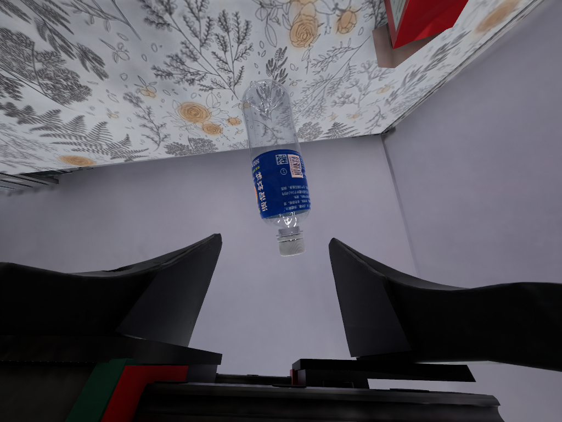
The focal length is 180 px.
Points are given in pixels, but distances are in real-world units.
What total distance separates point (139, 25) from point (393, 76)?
28.1cm

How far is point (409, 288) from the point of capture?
0.064 m

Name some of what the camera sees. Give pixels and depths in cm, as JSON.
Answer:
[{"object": "clear bottle", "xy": [260, 106], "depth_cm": 19.6}]

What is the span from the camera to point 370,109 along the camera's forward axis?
0.985ft

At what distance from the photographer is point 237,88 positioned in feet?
0.693

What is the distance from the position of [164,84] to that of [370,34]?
0.219 m

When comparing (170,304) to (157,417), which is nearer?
(157,417)

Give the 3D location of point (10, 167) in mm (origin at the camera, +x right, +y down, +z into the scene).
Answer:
(-434, -70, 284)

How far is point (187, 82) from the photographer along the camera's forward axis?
0.192 metres

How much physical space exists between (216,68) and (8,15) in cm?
13.5

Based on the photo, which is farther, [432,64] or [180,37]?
[432,64]

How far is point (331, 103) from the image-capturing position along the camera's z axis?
0.267 metres

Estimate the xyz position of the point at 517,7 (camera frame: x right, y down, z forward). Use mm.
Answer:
(235, -202, 176)

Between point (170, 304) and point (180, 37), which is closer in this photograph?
point (170, 304)

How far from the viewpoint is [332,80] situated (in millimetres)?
225

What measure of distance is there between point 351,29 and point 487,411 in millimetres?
250

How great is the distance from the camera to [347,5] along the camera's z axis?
14.9 cm

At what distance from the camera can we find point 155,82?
186mm
